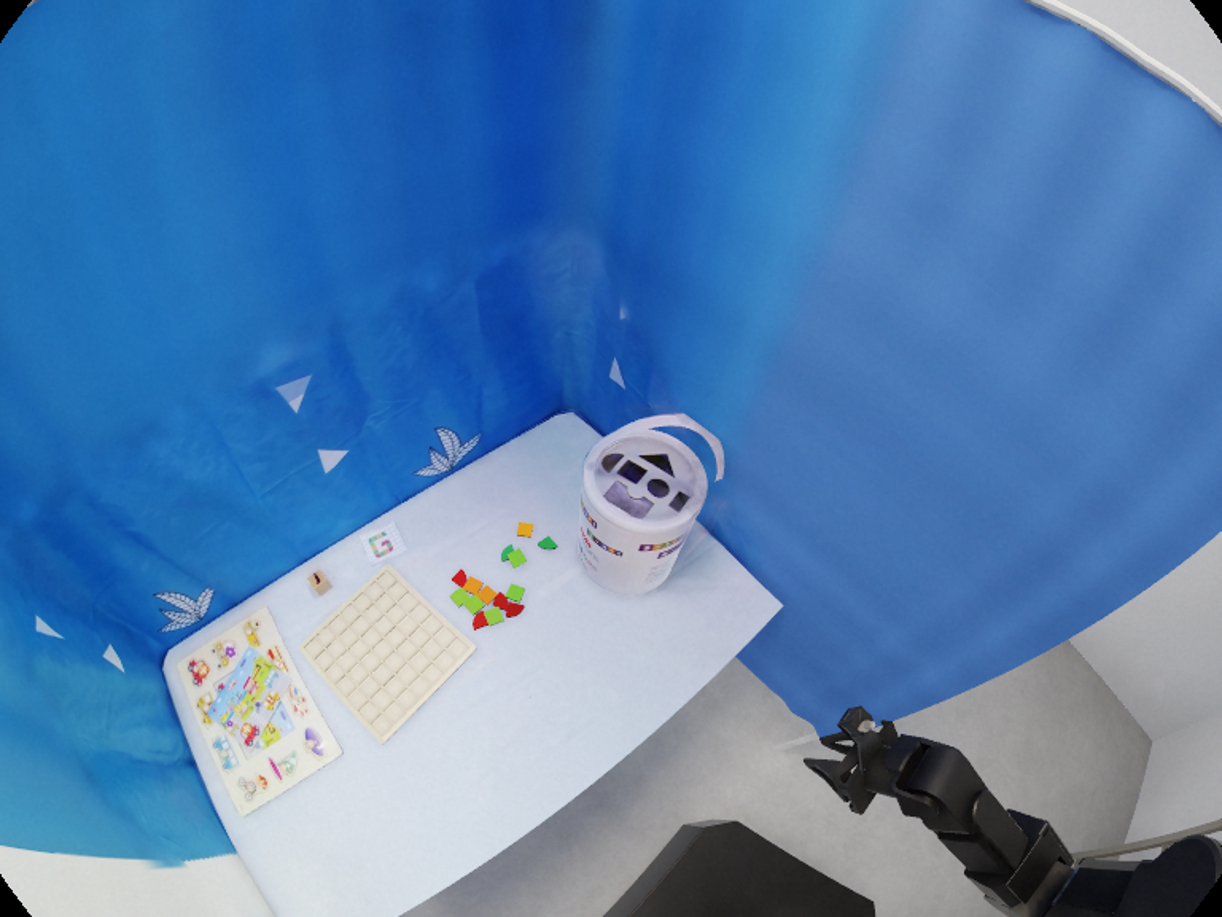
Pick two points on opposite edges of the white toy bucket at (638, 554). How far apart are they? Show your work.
Actual span ≈ 15.4 cm
Opposite edges: (579, 535), (674, 561)
Apparent span = √((674 - 579)² + (561 - 535)²) = 98 px
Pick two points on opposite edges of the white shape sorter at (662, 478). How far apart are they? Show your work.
Actual span ≈ 17.9 cm
Opposite edges: (601, 438), (703, 505)
Apparent span = √((703 - 601)² + (505 - 438)²) = 122 px
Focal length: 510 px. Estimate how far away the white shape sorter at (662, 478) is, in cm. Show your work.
Depth = focal length × actual span / apparent span = 510 × 17.9 / 122 = 74.8 cm
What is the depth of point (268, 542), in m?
0.680
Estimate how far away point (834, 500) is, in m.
0.661
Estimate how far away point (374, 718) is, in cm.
63.8
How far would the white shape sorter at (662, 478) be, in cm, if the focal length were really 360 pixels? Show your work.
Depth = focal length × actual span / apparent span = 360 × 17.9 / 122 = 52.8 cm
